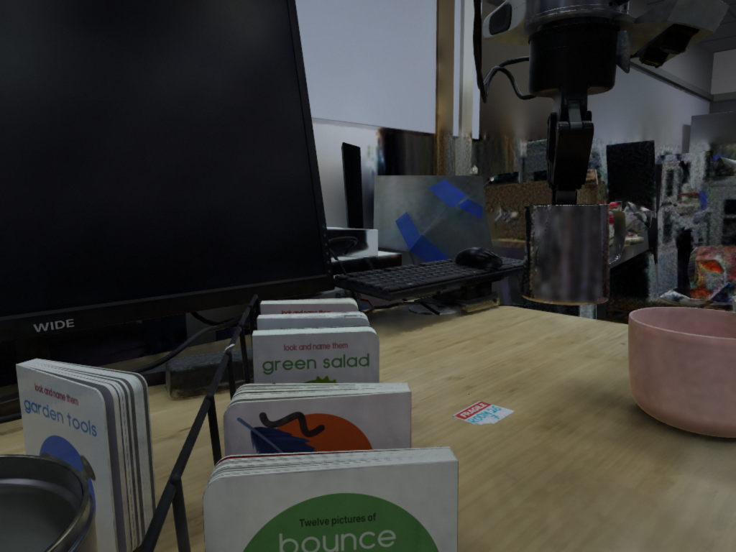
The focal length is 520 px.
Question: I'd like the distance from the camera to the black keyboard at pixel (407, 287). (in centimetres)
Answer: 76.6 cm

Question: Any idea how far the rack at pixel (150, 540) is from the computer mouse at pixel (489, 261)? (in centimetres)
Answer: 84.1 cm

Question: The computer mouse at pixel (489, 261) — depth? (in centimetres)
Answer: 92.5 cm

